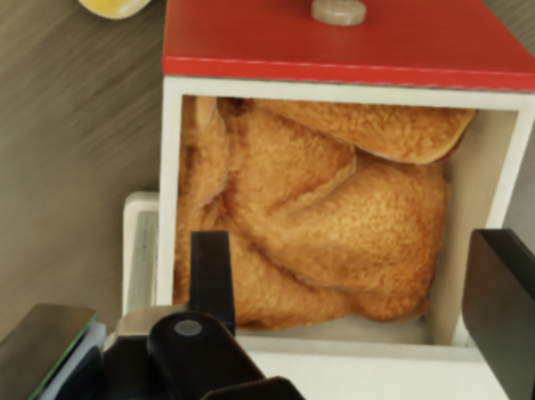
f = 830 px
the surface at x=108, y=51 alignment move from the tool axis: 6.6 cm left; 0.7 cm up
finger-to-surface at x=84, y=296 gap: 25.7 cm
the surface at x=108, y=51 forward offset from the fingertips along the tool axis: 18.7 cm
